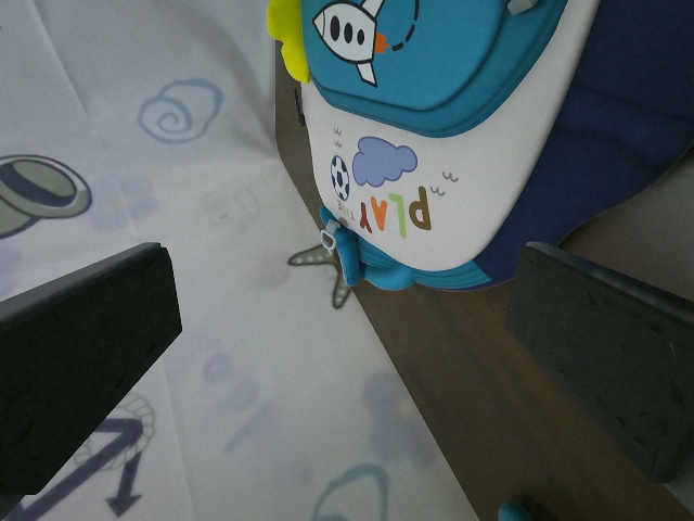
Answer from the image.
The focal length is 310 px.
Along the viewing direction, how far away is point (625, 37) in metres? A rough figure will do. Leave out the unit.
0.10
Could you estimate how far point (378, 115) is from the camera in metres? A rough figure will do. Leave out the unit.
0.20
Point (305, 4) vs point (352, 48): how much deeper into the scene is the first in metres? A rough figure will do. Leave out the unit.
0.03
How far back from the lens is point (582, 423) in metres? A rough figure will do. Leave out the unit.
0.20
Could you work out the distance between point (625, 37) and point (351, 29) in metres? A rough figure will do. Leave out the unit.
0.14
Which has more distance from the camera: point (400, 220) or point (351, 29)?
point (400, 220)
